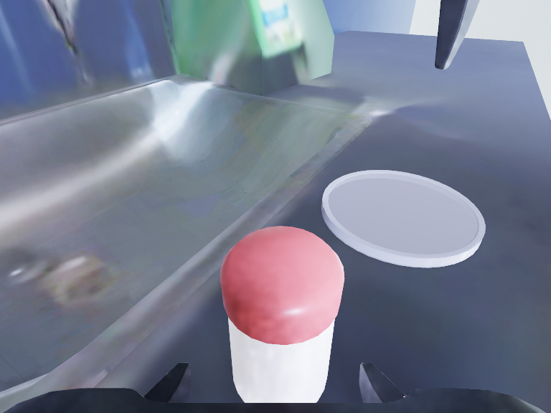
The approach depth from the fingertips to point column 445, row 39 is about 1.6 inches.
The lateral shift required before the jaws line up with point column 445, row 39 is 2.7 inches to the right.
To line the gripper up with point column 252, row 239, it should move 0.3 inches to the left and 2.1 inches up.
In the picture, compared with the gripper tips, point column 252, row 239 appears higher.
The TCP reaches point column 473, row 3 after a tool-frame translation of 3.1 inches to the right, 5.4 inches up and 1.6 inches forward.
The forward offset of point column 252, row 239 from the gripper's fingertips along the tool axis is 0.2 inches.
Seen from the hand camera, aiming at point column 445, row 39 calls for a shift up.
